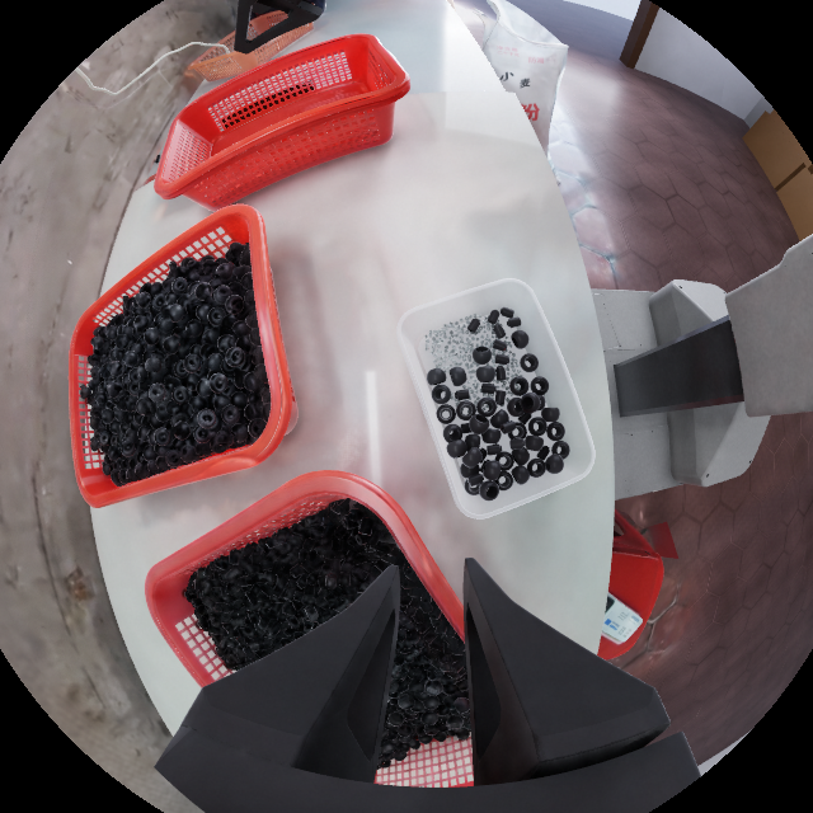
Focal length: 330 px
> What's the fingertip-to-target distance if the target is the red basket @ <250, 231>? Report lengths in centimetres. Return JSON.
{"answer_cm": 29.3}
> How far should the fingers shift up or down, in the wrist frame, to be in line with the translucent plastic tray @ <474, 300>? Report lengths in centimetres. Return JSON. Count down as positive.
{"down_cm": -10.3}
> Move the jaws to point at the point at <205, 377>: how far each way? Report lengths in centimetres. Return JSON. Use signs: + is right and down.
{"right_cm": -21.6, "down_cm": -4.0}
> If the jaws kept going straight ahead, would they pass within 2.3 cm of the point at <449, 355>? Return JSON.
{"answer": false}
